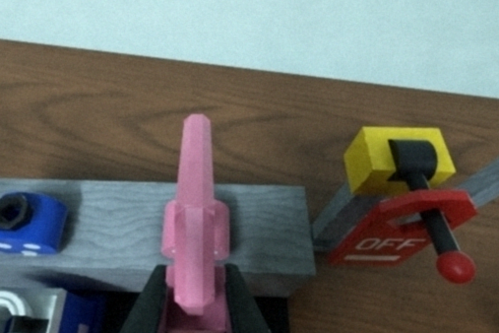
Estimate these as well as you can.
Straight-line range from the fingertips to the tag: 125 mm.
